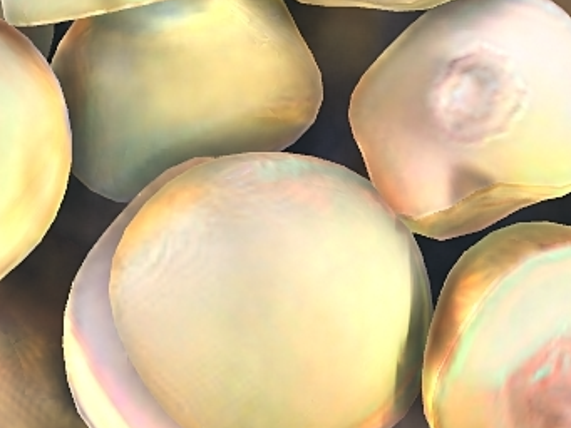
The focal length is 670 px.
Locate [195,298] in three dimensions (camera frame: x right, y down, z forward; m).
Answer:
(-0.016, 0.014, 0.113)

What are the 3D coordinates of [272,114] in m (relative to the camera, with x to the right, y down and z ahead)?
(-0.003, -0.021, 0.141)

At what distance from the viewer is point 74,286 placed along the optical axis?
121 mm

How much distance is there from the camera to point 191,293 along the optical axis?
114 mm

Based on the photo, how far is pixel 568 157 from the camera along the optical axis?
0.118m

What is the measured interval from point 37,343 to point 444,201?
0.292 ft

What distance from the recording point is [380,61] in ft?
0.489

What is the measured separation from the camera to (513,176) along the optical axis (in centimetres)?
12.3

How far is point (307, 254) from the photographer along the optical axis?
11.2 centimetres

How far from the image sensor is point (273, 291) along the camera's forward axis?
0.110m

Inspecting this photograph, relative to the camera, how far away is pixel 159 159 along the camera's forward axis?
138 mm

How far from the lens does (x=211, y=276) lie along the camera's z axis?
112mm

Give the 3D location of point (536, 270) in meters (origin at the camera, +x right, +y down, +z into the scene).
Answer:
(0.048, 0.011, 0.122)
